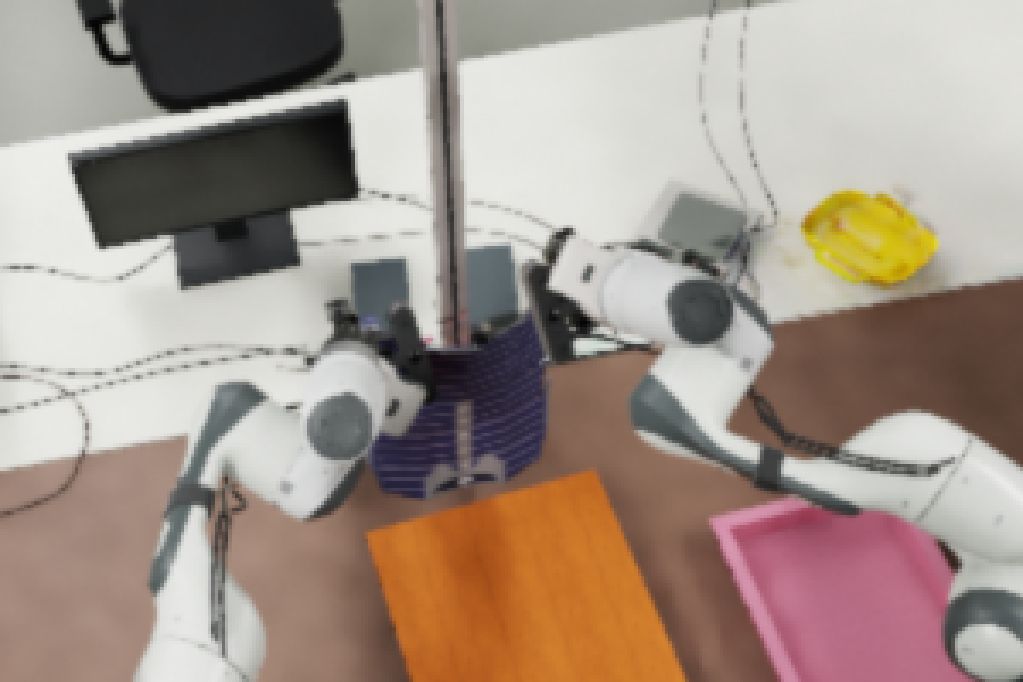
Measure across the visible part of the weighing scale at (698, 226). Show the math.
Actual size ≈ 17.7 cm
Endpoints: (651, 205), (745, 248)
Size in the image = √((745 - 651)² + (248 - 205)²) = 103 px
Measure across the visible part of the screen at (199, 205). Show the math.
Actual size ≈ 46.6 cm
Endpoints: (92, 227), (357, 174)
Size in the image = √((357 - 92)² + (227 - 174)²) = 270 px
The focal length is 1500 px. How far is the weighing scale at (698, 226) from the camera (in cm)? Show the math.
Distance = focal length · actual size / size in the image = 1500 · 17.7 / 103 = 257.8 cm
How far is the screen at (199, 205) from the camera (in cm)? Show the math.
Distance = focal length · actual size / size in the image = 1500 · 46.6 / 270 = 258.9 cm
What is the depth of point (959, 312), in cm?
246.7
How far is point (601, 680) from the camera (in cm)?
207.5
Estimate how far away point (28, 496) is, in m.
2.45
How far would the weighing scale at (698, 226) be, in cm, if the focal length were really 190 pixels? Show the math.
Distance = focal length · actual size / size in the image = 190 · 17.7 / 103 = 32.7 cm
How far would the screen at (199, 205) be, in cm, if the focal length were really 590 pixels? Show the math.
Distance = focal length · actual size / size in the image = 590 · 46.6 / 270 = 101.8 cm
